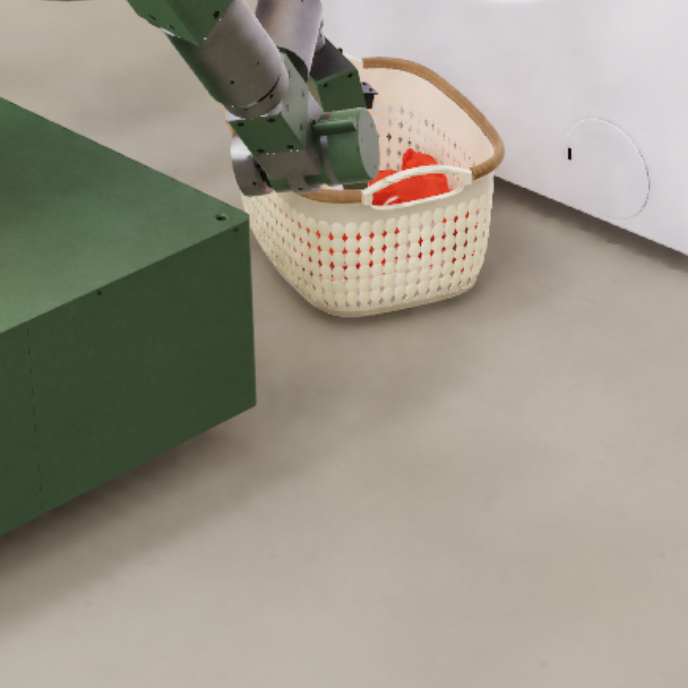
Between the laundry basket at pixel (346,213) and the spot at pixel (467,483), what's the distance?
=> 0.32 metres
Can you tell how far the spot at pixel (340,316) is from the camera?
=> I'd estimate 2.94 metres.
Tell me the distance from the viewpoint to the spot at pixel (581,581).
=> It's about 2.53 metres away.
